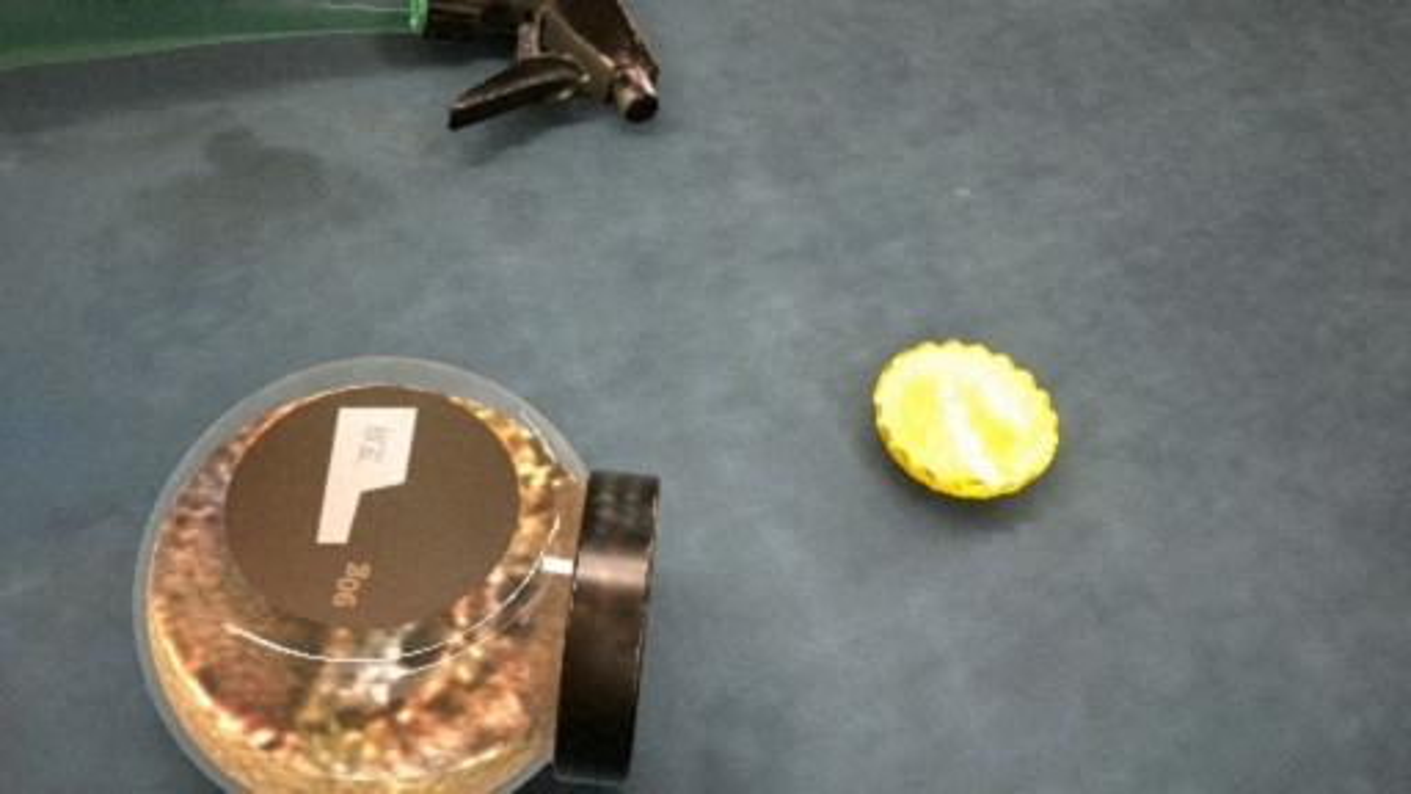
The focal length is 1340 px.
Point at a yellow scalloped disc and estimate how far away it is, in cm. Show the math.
Location: (974, 450)
Edge pixels: (881, 377), (1049, 462)
Size in pixels = √((1049 - 881)² + (462 - 377)²) = 188 px
Real size ≈ 4.9 cm
Distance = focal length × real size / size in pixels = 1340 × 4.9 / 188 = 34.9 cm
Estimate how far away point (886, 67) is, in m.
0.468
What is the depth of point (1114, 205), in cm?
44.0
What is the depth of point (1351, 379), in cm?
40.6
